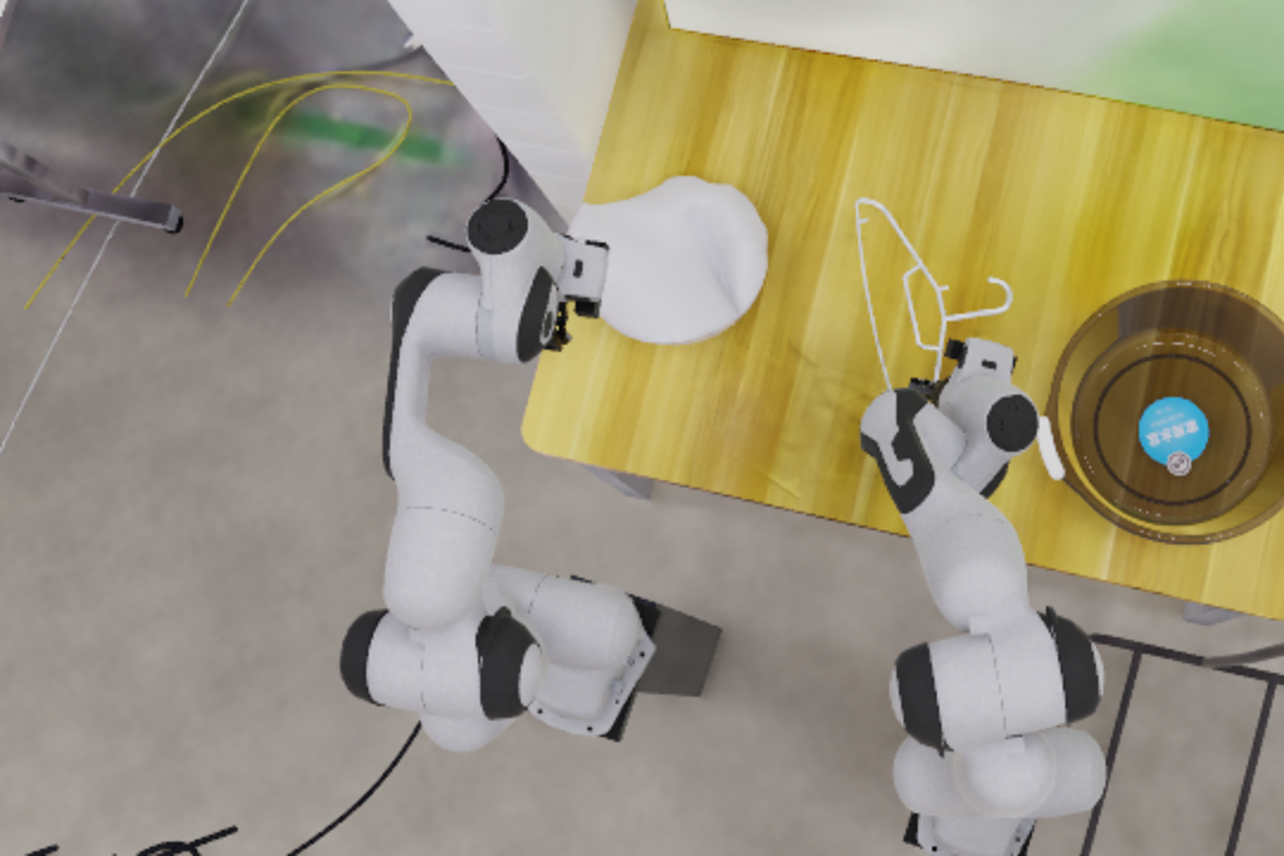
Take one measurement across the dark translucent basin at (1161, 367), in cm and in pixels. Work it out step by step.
Real size: about 37.5 cm
Opposite edges: (1126, 529), (1244, 294)
Apparent size = sqrt((1244 - 1126)^2 + (529 - 294)^2) = 263 px
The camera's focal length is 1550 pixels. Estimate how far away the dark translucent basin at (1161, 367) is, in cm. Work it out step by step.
Distance = focal length * real size / apparent size = 1550 * 37.5 / 263 = 221.0 cm
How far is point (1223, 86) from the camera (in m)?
2.29
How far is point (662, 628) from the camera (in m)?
2.44
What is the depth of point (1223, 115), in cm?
236.1
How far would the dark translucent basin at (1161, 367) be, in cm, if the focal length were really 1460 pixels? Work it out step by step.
Distance = focal length * real size / apparent size = 1460 * 37.5 / 263 = 208.2 cm
